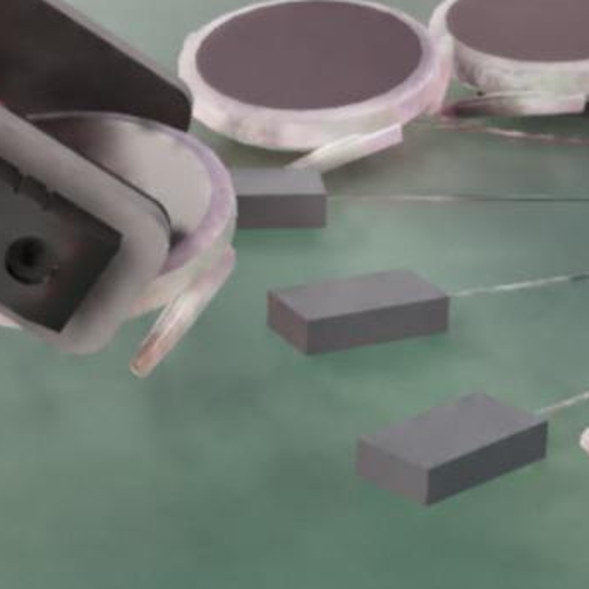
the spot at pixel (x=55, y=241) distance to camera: 0.371 metres
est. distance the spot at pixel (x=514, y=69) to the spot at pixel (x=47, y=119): 0.136 metres
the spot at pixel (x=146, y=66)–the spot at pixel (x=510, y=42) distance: 0.134 metres
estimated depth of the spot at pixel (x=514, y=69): 0.536 metres
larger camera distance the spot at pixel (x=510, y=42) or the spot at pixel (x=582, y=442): the spot at pixel (x=510, y=42)
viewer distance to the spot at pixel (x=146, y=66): 0.426 metres
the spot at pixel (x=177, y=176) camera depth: 0.410 metres
